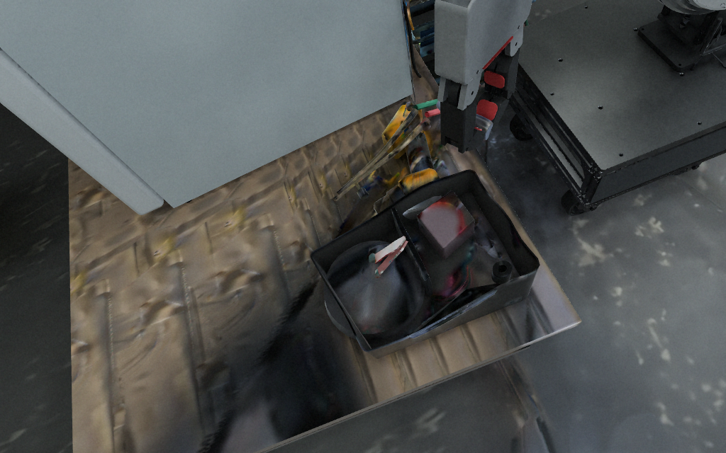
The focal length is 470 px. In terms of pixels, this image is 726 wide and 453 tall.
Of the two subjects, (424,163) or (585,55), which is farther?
(585,55)

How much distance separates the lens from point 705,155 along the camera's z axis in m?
1.21

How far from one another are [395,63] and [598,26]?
73.9 centimetres

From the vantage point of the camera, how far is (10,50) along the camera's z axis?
24.23 inches

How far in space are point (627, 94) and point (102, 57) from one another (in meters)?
1.15

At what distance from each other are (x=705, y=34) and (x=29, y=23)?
1.35 metres

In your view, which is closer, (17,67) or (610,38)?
(17,67)

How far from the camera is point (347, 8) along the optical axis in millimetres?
769

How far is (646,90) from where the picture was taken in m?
1.17

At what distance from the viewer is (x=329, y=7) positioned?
2.476ft

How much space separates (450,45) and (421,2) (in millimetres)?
1511

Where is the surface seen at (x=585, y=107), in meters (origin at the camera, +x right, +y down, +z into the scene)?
(0.559, -0.298, 1.176)

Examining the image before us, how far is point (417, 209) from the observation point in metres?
0.83

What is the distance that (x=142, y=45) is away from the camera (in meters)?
0.68

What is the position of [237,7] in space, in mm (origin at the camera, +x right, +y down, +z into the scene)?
(-185, -324, 694)

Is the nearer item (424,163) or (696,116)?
(424,163)

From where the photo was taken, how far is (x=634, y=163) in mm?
1113
